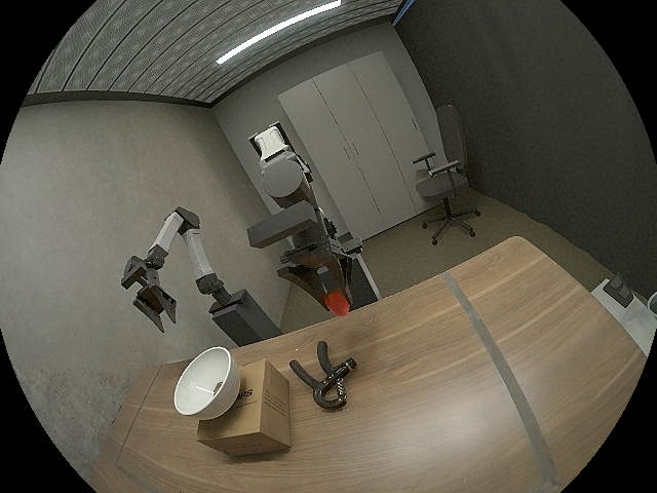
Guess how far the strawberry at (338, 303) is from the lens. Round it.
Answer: 36 centimetres
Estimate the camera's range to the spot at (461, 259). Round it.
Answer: 166 centimetres
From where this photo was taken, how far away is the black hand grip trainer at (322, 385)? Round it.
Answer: 35 centimetres
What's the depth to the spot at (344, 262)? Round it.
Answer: 37 centimetres
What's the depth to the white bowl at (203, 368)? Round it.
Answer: 36 centimetres
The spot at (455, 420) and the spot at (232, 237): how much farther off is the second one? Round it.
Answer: 177 centimetres
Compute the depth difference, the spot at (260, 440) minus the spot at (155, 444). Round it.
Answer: -8 centimetres
